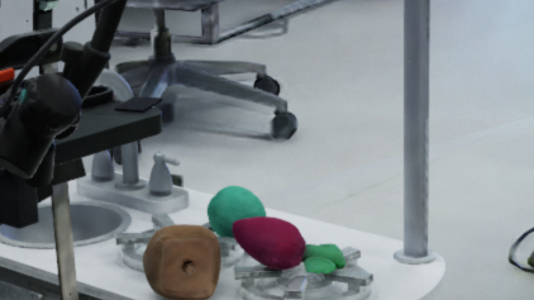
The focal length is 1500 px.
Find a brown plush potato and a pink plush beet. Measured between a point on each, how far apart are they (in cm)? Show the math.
Brown plush potato: pixel (191, 270), depth ≈ 147.1 cm
Pink plush beet: pixel (272, 232), depth ≈ 147.6 cm
Offset in the image plane ≈ 8.8 cm
Depth offset = 147.6 − 147.1 = 0.5 cm
Distance = √(offset in the image plane² + depth offset²) = √(8.8² + 0.5²) = 8.8 cm
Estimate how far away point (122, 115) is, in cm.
118.4
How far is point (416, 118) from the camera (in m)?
1.513
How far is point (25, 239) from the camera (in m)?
1.785
